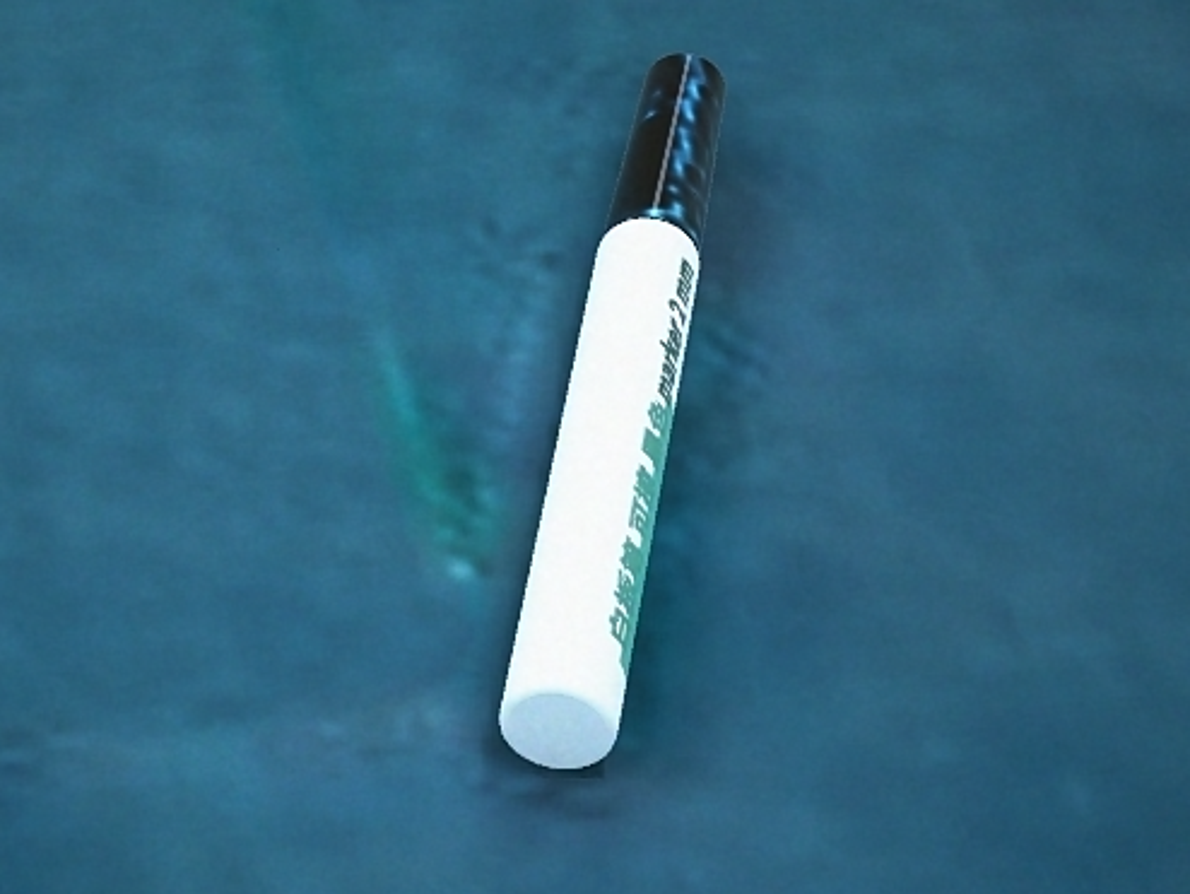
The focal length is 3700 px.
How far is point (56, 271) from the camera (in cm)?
56.3
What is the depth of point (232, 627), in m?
0.502
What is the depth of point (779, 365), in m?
0.545
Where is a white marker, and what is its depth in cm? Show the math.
Pixel: (651, 297)
Edges: (549, 483), (657, 503)
Span in the image = sqrt((657 - 549)**2 + (503 - 483)**2) = 110 px
True span ~ 1.5 cm
Depth = focal length * true span / span in the image = 3700 * 1.5 / 110 = 50.5 cm
